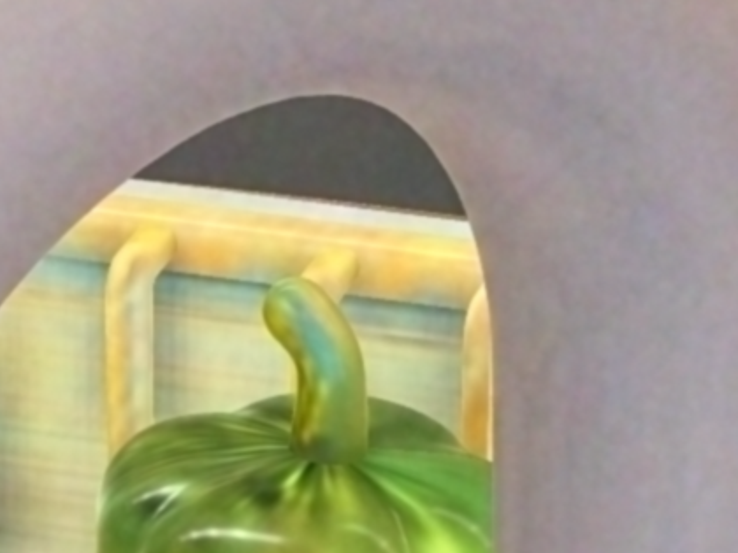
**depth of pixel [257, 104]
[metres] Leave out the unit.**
0.200

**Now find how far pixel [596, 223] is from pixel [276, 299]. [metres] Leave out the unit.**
0.237

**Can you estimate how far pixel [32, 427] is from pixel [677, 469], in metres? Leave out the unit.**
0.355

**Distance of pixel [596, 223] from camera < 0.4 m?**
Yep

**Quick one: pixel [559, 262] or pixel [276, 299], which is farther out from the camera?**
pixel [276, 299]

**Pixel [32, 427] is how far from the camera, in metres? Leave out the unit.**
0.581

